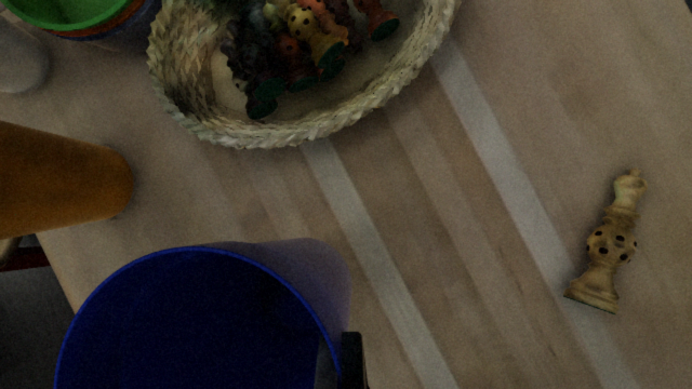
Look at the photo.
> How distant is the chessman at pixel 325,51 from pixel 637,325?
33.1 centimeters
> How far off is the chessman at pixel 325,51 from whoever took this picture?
25.2 centimeters
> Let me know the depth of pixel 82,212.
26.6 centimeters
